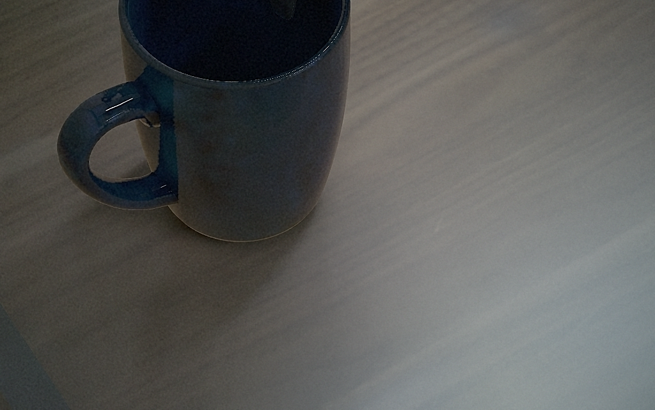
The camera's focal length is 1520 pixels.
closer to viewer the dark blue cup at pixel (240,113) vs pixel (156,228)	the dark blue cup at pixel (240,113)
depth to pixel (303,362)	58.0 centimeters
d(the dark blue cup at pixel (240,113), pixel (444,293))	12.2 centimeters
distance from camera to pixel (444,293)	60.0 centimeters
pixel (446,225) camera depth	62.1 centimeters
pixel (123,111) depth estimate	53.6 centimeters
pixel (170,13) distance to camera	59.4 centimeters
